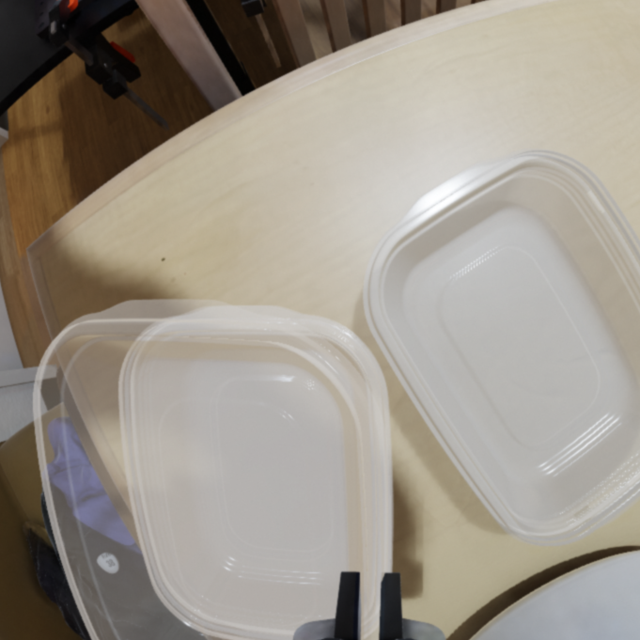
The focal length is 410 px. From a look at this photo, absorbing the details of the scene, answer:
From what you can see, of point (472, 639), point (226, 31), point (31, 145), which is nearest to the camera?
point (472, 639)

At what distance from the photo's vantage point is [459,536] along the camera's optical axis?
0.25m

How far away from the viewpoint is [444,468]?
250 millimetres

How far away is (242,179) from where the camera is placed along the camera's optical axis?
0.878 feet

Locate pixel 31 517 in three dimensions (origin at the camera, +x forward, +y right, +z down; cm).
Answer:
(72.1, -67.4, 44.8)

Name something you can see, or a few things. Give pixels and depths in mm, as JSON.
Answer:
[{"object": "clear bowl", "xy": [507, 289], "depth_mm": 229}]

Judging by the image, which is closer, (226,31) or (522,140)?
(522,140)

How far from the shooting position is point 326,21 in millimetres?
364

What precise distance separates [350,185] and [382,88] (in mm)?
76

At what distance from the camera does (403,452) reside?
25.4 cm

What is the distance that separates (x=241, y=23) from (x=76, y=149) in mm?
684

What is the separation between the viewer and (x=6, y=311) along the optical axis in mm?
1197

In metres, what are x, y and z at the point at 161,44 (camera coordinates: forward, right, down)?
(1.122, -0.572, -0.909)

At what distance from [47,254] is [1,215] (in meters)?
1.40

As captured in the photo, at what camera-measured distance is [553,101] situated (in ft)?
0.77

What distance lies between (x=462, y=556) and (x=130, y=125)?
1.38 m

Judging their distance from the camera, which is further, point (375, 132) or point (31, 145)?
point (31, 145)

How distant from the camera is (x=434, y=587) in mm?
252
